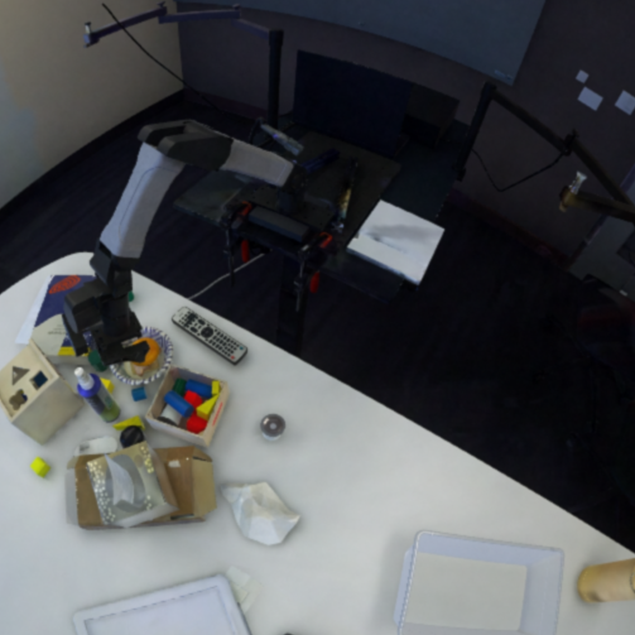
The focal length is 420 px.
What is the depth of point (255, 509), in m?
0.782
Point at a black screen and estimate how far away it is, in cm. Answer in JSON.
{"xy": [366, 121], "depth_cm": 105.5}
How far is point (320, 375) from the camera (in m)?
0.942
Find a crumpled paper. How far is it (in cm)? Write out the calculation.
Position in the image: (260, 515)
Edges: (228, 483), (285, 537)
Size in the image = sqrt((285 - 228)^2 + (537 - 483)^2) = 79 px
Actual size: about 15.3 cm
Distance from the camera = focal length * actual size / size in the image = 420 * 15.3 / 79 = 81.3 cm
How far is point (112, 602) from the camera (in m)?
0.678
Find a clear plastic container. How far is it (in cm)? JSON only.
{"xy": [525, 605], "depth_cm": 71.5}
